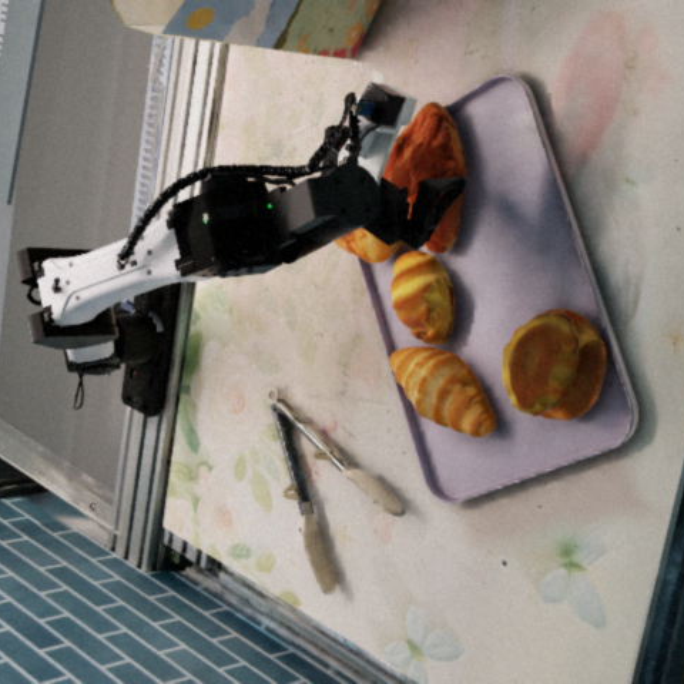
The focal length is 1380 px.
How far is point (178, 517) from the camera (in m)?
1.77
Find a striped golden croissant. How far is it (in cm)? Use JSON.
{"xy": [439, 375], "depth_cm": 138.2}
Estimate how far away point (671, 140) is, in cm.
122.5
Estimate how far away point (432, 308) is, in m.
1.39
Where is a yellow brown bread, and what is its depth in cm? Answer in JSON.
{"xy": [529, 356], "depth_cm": 127.2}
